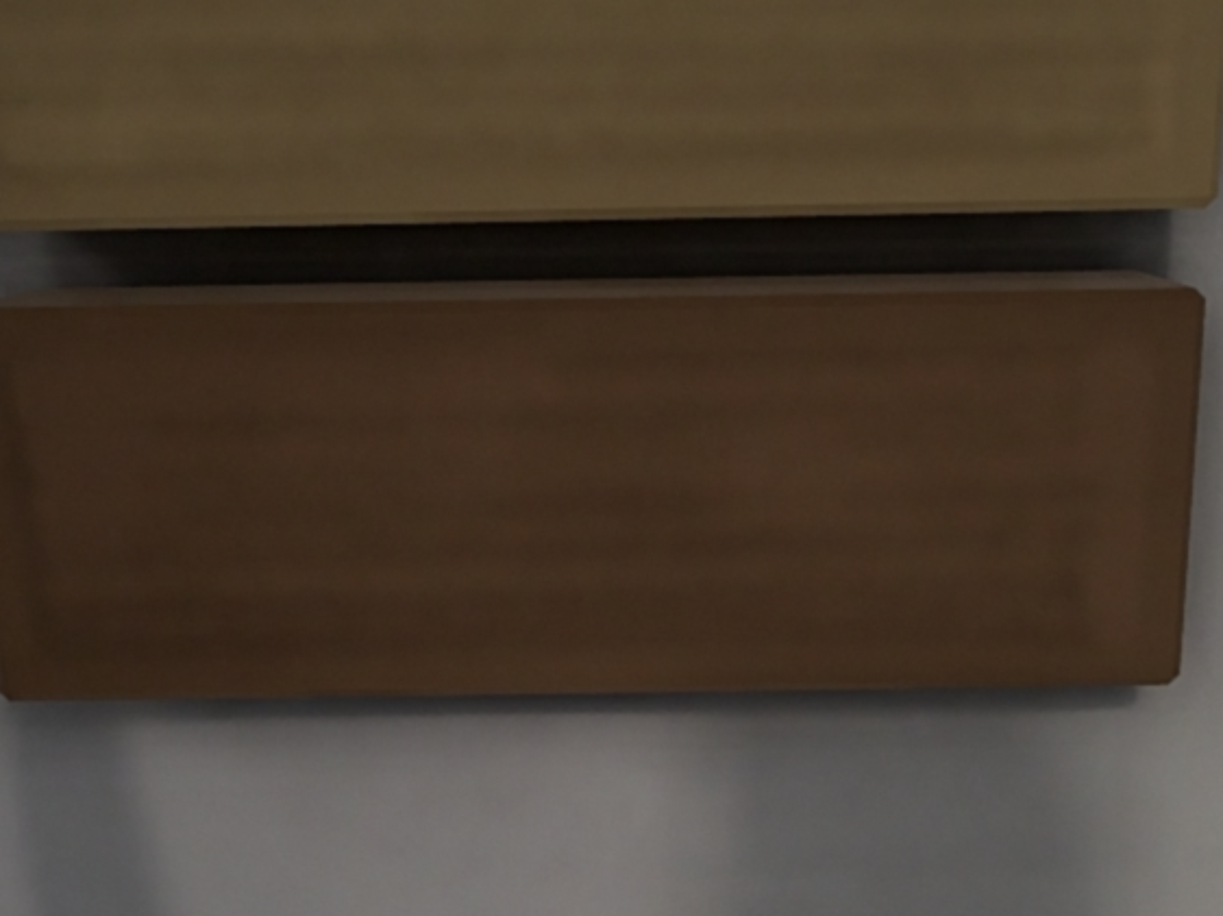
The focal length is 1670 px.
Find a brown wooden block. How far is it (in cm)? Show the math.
Pixel: (695, 538)
Edge pixels: (577, 280), (584, 694)
Size in pixels = sqrt((584 - 577)^2 + (694 - 280)^2) = 414 px
True size ≈ 2.3 cm
Distance = focal length * true size / size in pixels = 1670 * 2.3 / 414 = 9.3 cm
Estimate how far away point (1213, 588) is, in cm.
10.6
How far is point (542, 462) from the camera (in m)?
0.090
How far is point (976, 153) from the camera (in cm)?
8.6
